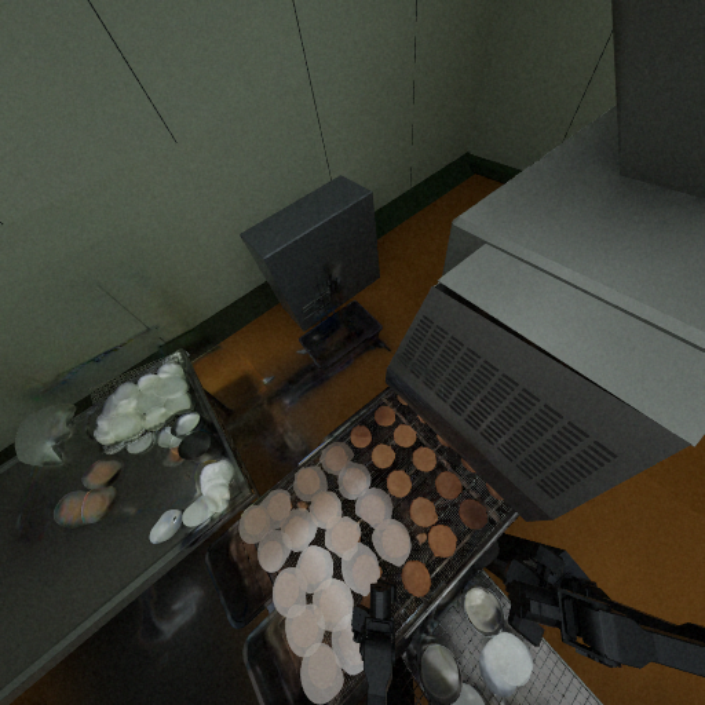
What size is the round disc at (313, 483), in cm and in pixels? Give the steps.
Actual size ≈ 13.7 cm
Edges: (293, 483), (327, 483)
Apparent size = 327 - 293 = 34 px
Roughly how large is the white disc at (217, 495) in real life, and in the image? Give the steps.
Actual size ≈ 13.7 cm
Edges: (211, 483), (224, 509)
Apparent size = √((224 - 211)² + (509 - 483)²) = 29 px
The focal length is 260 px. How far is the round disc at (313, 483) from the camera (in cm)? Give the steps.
Depth = focal length · actual size / apparent size = 260 · 13.7 / 34 = 104.8 cm
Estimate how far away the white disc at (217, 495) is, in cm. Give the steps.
Depth = focal length · actual size / apparent size = 260 · 13.7 / 29 = 122.8 cm
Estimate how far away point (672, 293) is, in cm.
64.3
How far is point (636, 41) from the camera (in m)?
0.614
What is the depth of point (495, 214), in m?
0.891
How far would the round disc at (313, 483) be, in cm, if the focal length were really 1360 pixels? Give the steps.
Depth = focal length · actual size / apparent size = 1360 · 13.7 / 34 = 548.0 cm
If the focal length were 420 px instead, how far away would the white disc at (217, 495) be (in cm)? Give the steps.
Depth = focal length · actual size / apparent size = 420 · 13.7 / 29 = 198.4 cm
